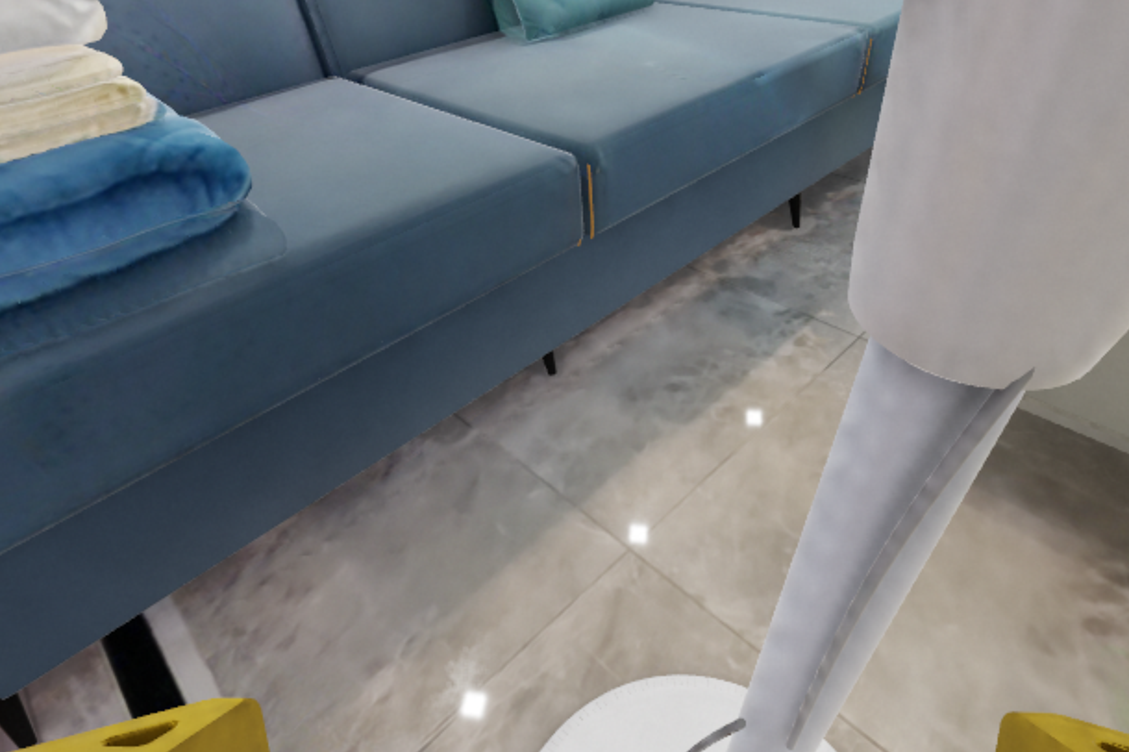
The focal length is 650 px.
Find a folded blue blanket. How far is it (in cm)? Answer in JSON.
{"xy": [10, 254], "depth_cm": 50.8}
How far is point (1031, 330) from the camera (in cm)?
12.8
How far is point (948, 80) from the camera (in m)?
0.114
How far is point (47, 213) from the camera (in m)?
0.511
